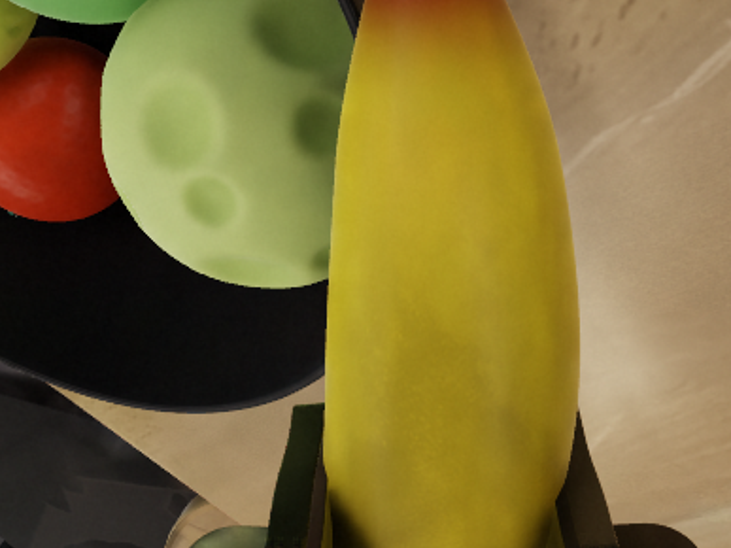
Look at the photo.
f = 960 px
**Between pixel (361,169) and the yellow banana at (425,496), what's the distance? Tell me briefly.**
The straight-line distance between pixel (361,169) and the yellow banana at (425,496) is 43 mm.

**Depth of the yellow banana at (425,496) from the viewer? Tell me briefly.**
Measured from the camera, the yellow banana at (425,496) is 122 mm away.

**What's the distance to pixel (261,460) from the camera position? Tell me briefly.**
The camera sees pixel (261,460) at a depth of 360 mm.

